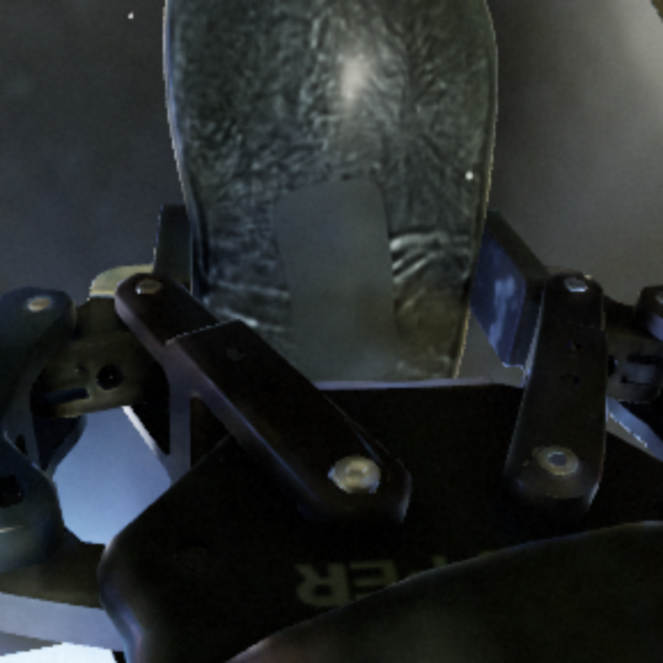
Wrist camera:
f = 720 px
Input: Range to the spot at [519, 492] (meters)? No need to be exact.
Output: 0.08m
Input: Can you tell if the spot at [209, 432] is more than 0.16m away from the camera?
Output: nope
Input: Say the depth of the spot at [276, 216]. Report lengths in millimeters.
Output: 147mm
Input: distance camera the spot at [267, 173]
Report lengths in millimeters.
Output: 142mm
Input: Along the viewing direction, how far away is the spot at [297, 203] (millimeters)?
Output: 146mm
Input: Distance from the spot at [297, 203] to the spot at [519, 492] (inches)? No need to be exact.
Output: 3in
